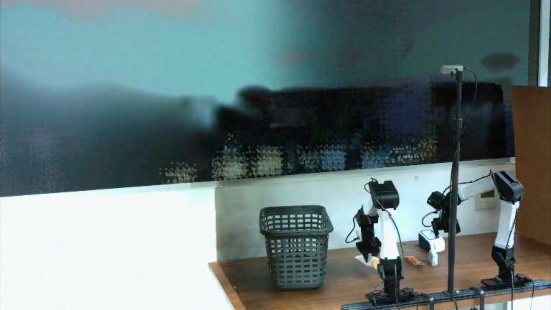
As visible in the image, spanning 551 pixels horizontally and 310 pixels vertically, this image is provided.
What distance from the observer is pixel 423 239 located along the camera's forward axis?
323.7 cm

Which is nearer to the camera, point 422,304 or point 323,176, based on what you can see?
point 422,304

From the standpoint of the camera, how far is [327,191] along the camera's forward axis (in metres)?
3.27

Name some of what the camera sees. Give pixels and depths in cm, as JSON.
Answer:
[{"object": "dark grey plastic basket", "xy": [289, 280], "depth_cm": 271.5}]

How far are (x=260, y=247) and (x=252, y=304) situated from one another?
0.61 meters

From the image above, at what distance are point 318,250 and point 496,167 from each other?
1.31 metres

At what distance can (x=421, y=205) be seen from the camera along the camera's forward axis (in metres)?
3.41

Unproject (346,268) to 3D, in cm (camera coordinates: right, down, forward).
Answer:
(32.7, 51.7, 303.3)

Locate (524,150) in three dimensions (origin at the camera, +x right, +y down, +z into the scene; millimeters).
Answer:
(1281, -24, 3417)

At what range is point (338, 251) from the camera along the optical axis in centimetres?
328.1

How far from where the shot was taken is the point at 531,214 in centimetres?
341.0

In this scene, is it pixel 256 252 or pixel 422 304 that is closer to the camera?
pixel 422 304

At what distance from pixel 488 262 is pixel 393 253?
74.0 centimetres

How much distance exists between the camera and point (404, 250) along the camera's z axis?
10.698 ft

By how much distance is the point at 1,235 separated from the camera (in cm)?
291.6

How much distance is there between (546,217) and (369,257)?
39.84 inches

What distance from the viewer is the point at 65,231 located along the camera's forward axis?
298.2 cm

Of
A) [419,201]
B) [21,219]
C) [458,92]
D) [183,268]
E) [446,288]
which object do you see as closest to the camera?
[458,92]
